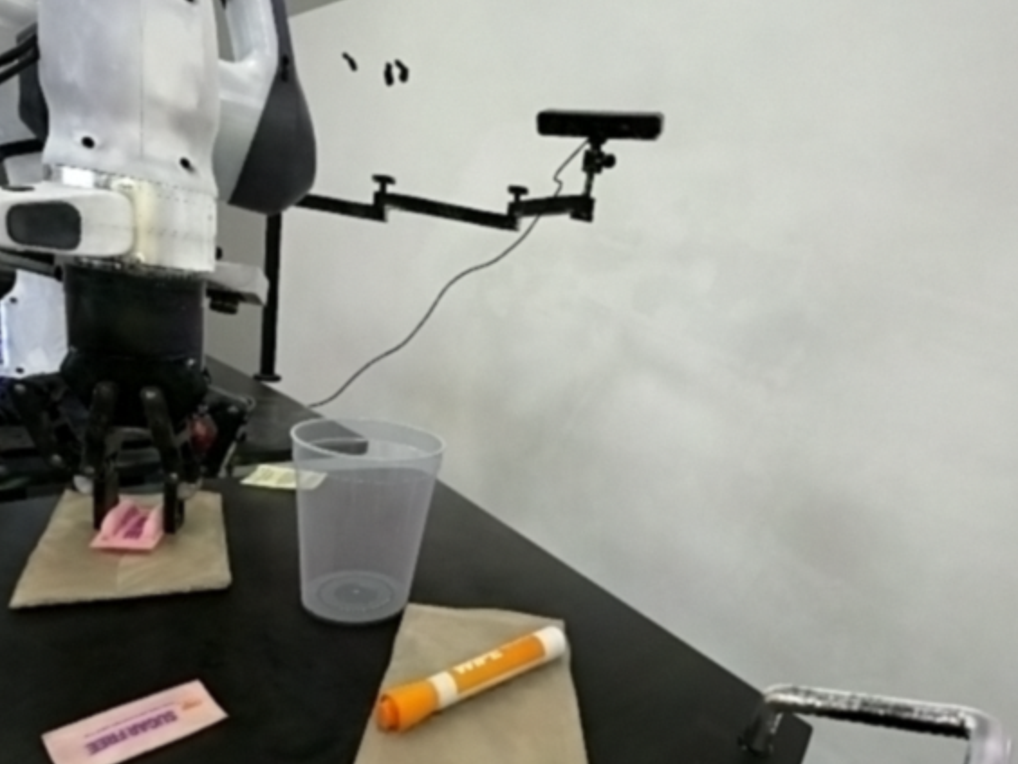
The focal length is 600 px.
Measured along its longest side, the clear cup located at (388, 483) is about 14 cm.
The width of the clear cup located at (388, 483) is 8 cm.
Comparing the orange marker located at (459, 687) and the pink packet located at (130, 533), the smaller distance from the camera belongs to the orange marker.
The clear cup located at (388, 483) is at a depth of 34 cm.
